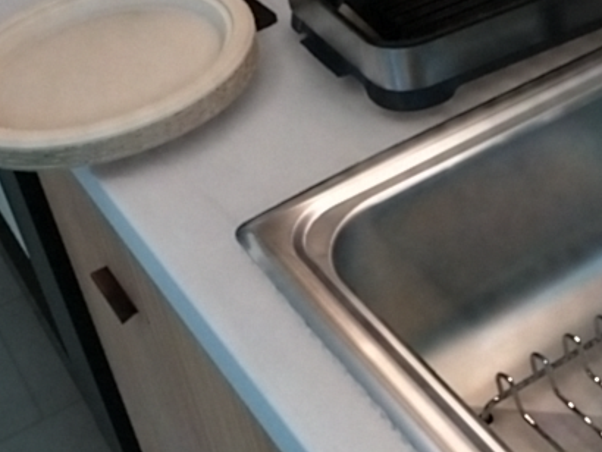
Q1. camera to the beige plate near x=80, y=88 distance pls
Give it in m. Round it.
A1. Around 0.81 metres.

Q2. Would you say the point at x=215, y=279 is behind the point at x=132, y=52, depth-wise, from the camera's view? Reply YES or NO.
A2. NO.

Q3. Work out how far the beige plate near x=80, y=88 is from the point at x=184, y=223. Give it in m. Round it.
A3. Around 0.17 metres.

